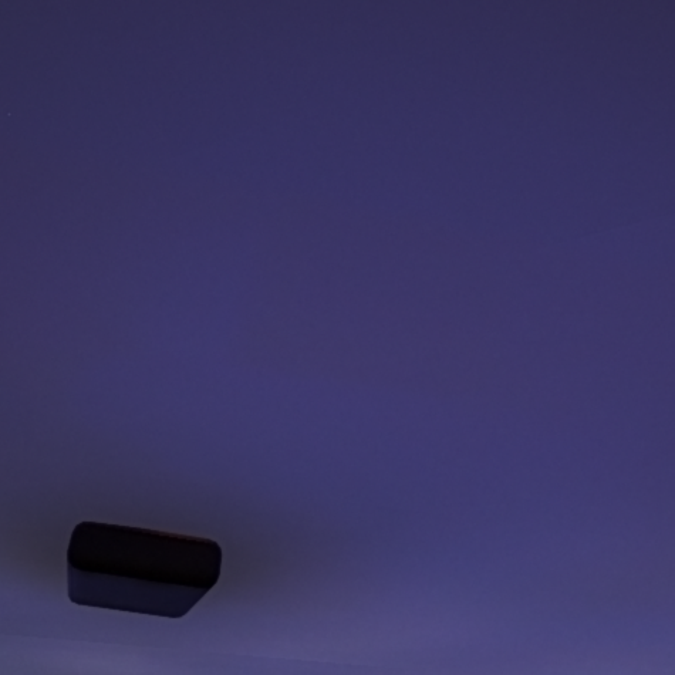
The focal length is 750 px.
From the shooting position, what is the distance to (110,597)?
0.322 meters

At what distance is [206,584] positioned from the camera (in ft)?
0.921

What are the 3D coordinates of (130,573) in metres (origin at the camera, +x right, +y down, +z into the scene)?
(-0.077, 0.090, 0.276)

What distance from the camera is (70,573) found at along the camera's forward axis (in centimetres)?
29.1

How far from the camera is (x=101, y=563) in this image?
0.274 meters

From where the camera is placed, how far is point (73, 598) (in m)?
0.339

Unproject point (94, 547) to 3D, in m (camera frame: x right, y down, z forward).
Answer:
(-0.089, 0.080, 0.275)

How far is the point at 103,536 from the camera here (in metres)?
0.279

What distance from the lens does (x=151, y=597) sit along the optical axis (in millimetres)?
311

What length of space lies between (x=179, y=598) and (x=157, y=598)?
0.040ft

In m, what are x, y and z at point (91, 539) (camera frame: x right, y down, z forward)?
(-0.091, 0.078, 0.277)

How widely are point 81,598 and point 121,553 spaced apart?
75 mm

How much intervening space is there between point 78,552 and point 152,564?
27 millimetres

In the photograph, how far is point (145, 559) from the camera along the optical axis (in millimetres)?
278

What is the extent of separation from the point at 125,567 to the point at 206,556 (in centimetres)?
3.0

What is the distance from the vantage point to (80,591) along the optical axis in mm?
316
